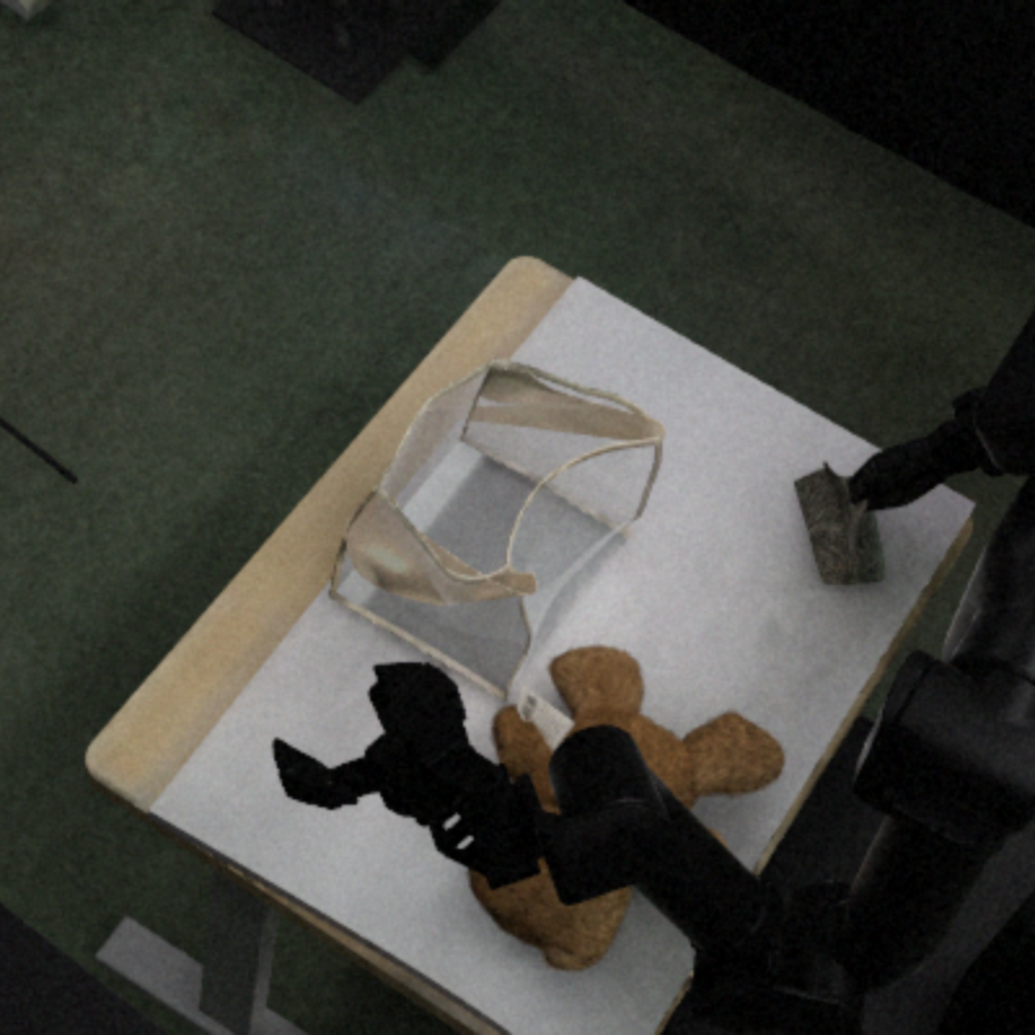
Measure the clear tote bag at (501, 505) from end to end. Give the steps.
Physical span ≈ 30.9 cm
Opposite edges: (410, 643), (582, 385)
Span in the image = √((582 - 410)² + (643 - 385)²) = 310 px
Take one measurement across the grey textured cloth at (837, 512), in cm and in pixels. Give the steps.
Physical span ≈ 13.6 cm
Opposite edges: (823, 460), (858, 584)
Span in the image = √((858 - 823)² + (584 - 460)²) = 129 px
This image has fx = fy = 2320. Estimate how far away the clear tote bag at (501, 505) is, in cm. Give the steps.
Depth = focal length · physical span / span in the image = 2320 · 30.9 / 310 = 231.3 cm
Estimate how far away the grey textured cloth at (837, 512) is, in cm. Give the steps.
Depth = focal length · physical span / span in the image = 2320 · 13.6 / 129 = 244.6 cm
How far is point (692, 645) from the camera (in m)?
2.37
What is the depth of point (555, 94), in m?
3.60
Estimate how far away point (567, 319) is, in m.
2.57
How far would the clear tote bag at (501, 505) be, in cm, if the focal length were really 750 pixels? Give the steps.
Depth = focal length · physical span / span in the image = 750 · 30.9 / 310 = 74.8 cm
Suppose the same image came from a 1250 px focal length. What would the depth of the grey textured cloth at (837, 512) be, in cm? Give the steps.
Depth = focal length · physical span / span in the image = 1250 · 13.6 / 129 = 131.8 cm
